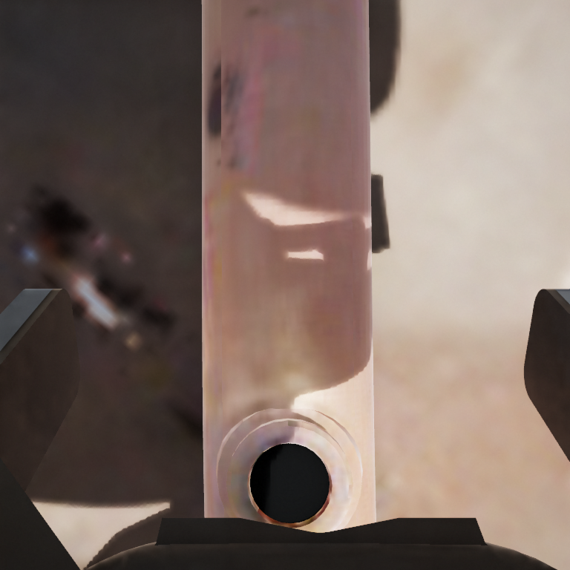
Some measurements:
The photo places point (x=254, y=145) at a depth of 14.8 centimeters.
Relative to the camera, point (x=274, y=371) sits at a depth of 14.5 centimeters.
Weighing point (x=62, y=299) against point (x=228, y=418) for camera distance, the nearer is point (x=62, y=299).
